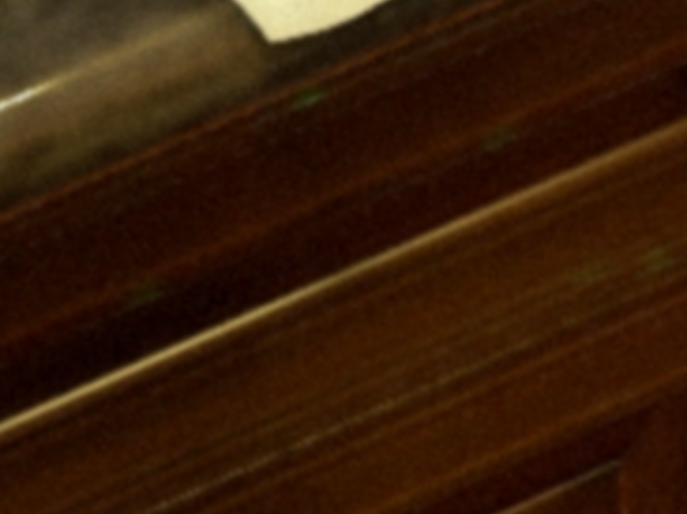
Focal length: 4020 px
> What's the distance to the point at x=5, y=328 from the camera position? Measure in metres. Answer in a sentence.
That's 0.843 m.
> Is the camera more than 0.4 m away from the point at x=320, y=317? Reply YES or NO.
YES.
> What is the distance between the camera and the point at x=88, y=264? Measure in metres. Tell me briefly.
Around 0.836 m.
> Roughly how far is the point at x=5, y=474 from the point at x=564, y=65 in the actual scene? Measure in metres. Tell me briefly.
Straight line: 0.157 m.
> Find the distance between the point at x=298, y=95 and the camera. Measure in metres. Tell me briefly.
About 0.815 m from the camera.
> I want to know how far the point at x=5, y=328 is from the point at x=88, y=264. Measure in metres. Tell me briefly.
Just about 0.023 m.
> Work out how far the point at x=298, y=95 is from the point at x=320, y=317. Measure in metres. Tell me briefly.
approx 0.099 m
